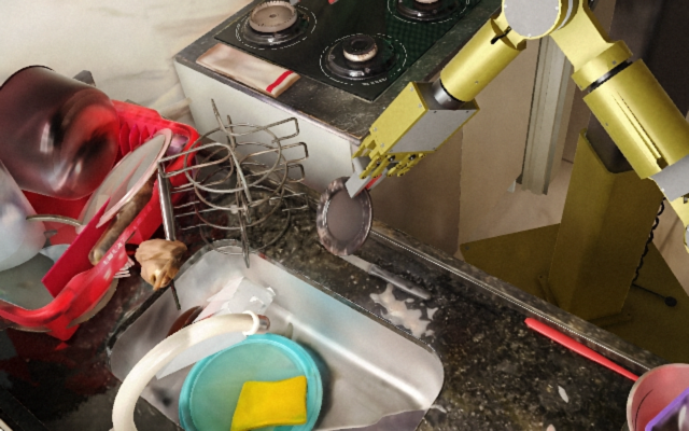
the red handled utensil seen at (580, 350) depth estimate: 90.0 cm
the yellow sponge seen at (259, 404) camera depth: 97.4 cm
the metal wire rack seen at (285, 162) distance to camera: 107.2 cm
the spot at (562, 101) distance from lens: 200.6 cm
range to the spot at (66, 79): 107.8 cm
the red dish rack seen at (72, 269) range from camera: 97.5 cm
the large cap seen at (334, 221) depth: 94.8 cm
